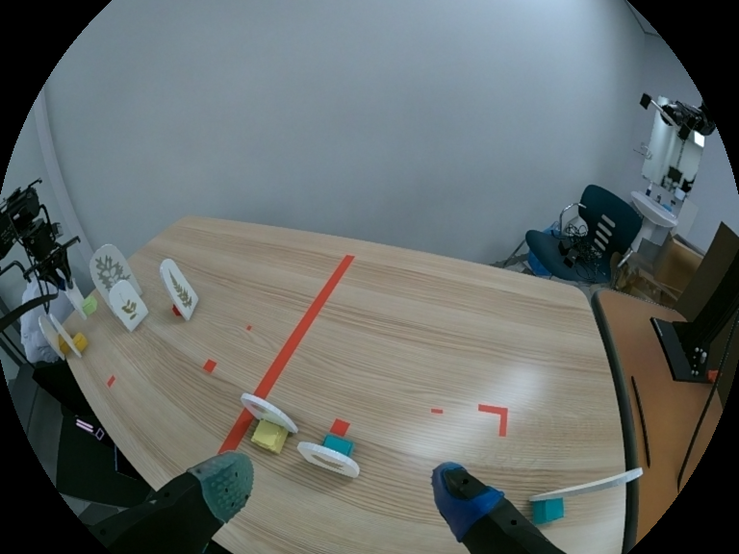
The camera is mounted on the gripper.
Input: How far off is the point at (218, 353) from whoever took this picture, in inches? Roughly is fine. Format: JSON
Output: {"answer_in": 14}
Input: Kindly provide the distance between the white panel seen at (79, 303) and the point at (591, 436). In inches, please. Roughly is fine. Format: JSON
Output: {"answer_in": 37}
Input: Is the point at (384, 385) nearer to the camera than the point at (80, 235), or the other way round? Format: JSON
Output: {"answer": "point at (384, 385)"}
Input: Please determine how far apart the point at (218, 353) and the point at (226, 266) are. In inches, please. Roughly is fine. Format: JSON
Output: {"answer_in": 9}
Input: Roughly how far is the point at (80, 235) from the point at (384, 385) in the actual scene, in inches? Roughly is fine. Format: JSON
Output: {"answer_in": 47}
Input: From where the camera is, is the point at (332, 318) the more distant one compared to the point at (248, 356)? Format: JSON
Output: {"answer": true}
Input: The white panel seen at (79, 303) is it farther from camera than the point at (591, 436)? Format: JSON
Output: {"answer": true}
